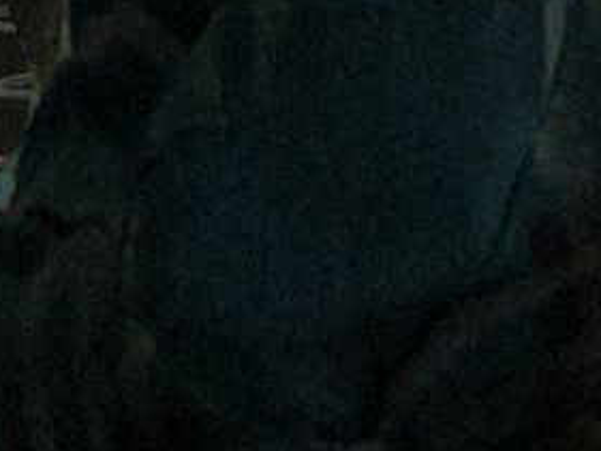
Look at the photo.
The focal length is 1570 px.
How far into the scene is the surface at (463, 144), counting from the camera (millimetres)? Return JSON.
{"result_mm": 167}

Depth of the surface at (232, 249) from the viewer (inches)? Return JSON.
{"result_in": 6.8}

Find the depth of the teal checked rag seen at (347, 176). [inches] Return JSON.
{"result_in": 6.7}

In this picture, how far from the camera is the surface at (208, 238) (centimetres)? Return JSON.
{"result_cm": 17.5}

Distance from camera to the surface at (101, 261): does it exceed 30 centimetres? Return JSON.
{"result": false}

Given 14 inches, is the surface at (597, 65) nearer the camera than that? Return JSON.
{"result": true}

